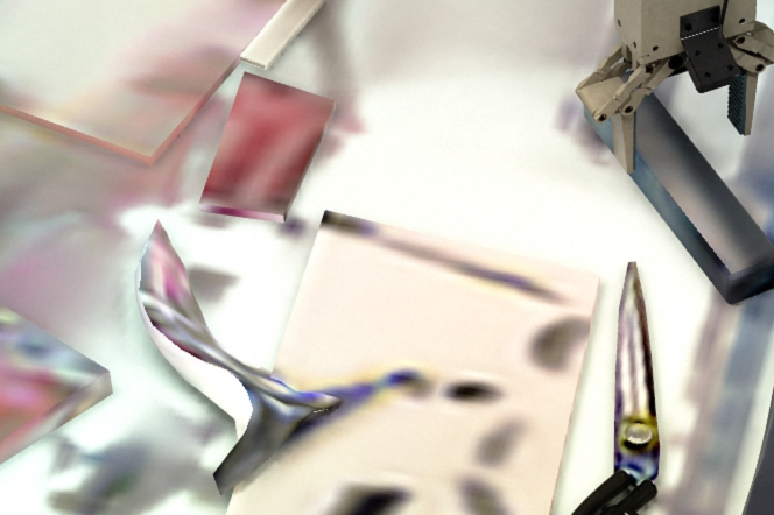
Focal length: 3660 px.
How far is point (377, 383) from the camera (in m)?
2.327
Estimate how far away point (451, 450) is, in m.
2.287
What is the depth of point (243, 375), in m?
2.299
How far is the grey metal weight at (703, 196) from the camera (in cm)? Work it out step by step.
Physical span ≈ 4.7 cm
Edge pixels: (667, 225), (723, 181)
Apparent span = √((723 − 667)² + (225 − 181)²) = 71 px
Distance from the camera = focal length × physical span / apparent span = 3660 × 4.7 / 71 = 242.3 cm
